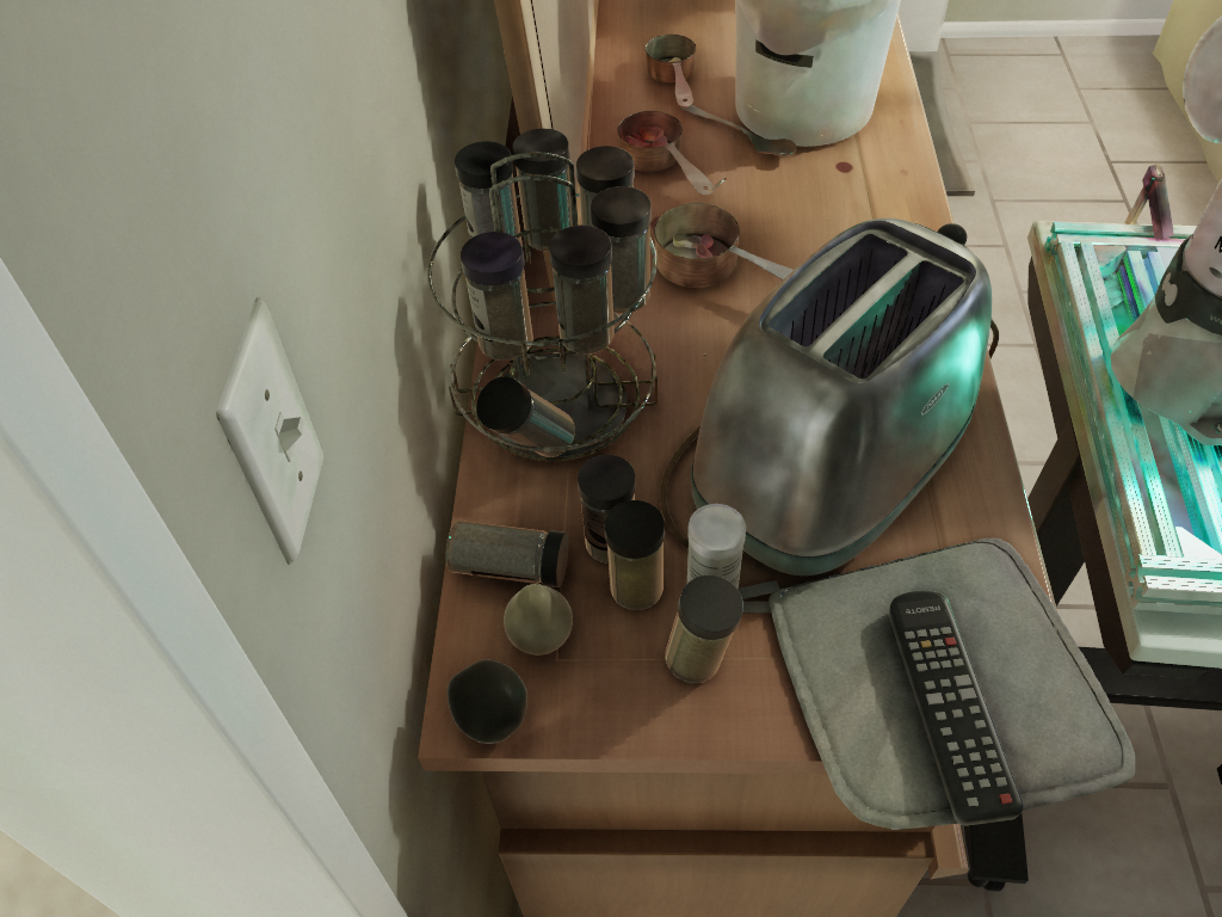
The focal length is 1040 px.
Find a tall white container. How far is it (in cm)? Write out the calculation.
Location: (829, 96)
Edge pixels: (735, 73), (881, 73)
Apparent size = 881 - 735 = 146 px
True size: about 16.0 cm
Distance = focal length * true size / apparent size = 1040 * 16.0 / 146 = 114.0 cm
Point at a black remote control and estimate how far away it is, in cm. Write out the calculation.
Location: (942, 694)
Edge pixels: (915, 591), (992, 822)
Apparent size = sqrt((992 - 915)^2 + (822 - 591)^2) = 243 px
True size: about 17.2 cm
Distance = focal length * true size / apparent size = 1040 * 17.2 / 243 = 73.6 cm
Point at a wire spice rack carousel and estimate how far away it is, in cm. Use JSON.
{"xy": [584, 379], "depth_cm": 95.6}
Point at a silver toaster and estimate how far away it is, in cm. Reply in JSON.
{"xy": [838, 405], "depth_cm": 70.5}
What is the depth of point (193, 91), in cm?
40.5
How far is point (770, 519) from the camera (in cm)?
78.1
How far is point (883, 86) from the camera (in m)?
1.24
